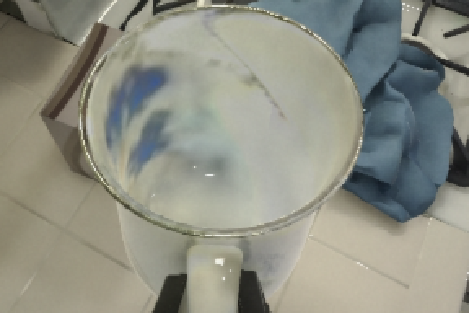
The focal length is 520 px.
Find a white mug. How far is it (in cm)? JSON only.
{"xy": [209, 111], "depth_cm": 22.8}
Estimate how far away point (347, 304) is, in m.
0.497
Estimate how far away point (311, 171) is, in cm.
19.6
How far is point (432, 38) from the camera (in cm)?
68.6
